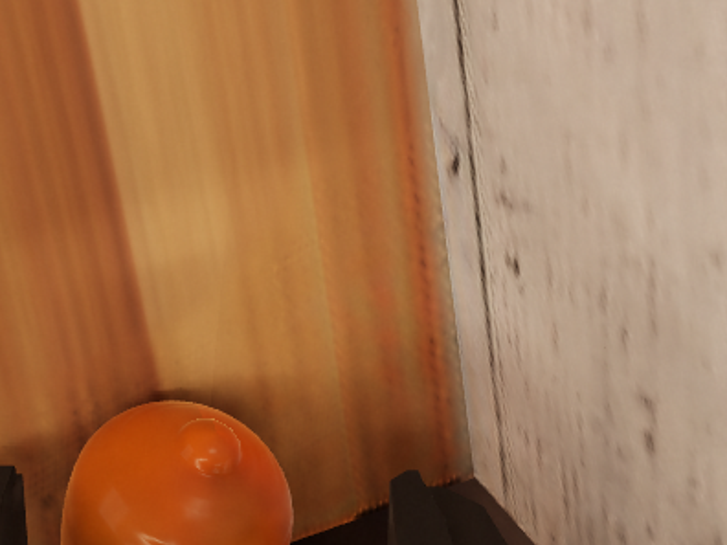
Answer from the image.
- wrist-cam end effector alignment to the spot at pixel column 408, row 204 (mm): 31 to the right and 37 up
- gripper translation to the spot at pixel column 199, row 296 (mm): 2 to the left, 26 up and 23 forward
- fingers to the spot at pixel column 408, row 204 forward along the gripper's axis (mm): 34
